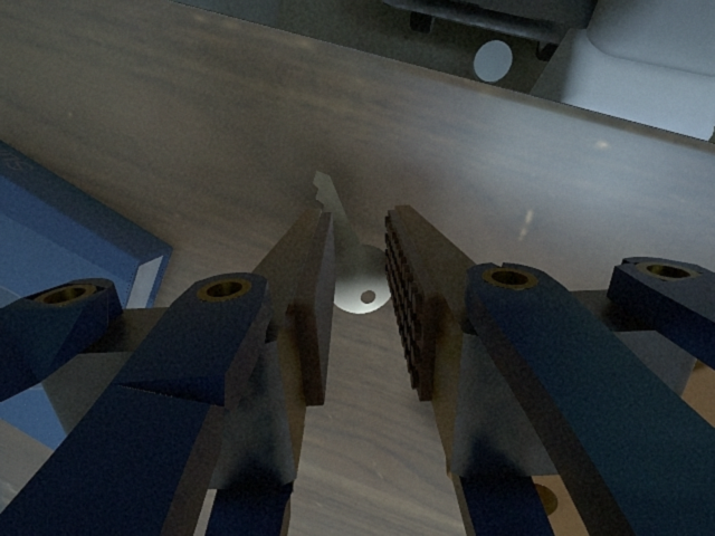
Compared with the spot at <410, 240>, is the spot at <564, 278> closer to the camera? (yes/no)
No
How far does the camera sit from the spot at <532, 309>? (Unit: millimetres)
34
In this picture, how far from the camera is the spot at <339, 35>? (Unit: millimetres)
894
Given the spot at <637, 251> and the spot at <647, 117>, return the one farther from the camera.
spot at <647, 117>
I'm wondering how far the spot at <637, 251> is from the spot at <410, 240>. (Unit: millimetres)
115
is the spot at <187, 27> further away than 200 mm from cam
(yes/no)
No
